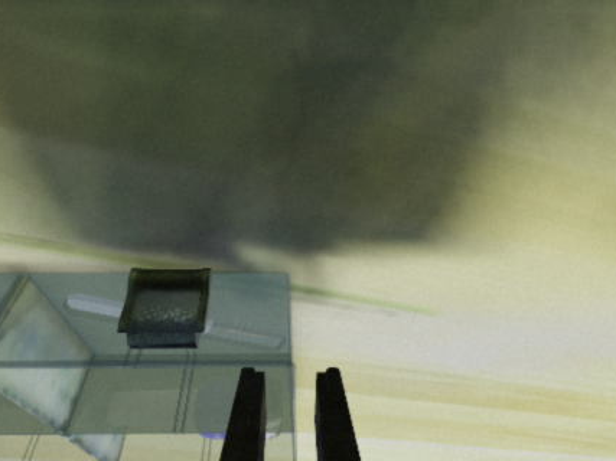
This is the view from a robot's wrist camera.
Q1. If you measured straight from pixel <359, 228> to pixel <162, 26> with a ruler, what would you get?
(A) 0.16 m (B) 0.08 m (C) 0.33 m
A1. B

Q2. Am I right that pixel <486, 226> is closer to the camera than pixel <465, 74>, or not?
(A) No (B) Yes
A2. A

Q3. Along the viewing direction, how far away is pixel <403, 382>?
(A) 0.37 m (B) 0.21 m
A3. B

Q4. From the camera, how far is pixel <359, 228>?
(A) 0.12 m (B) 0.26 m (C) 1.22 m (D) 0.57 m
A4. A

Q5. Depth-wise, which is further back, pixel <502, 244> or pixel <162, 26>?
(A) pixel <162, 26> (B) pixel <502, 244>
A5. B

Q6. From this vantage point, how far off is pixel <38, 404>?
(A) 0.04 m (B) 0.02 m (C) 0.07 m (D) 0.14 m
A6. D

Q7. What's the 3D distance pixel <502, 244> to pixel <403, 382>?
(A) 0.06 m (B) 0.23 m (C) 0.47 m (D) 0.12 m
A7. D

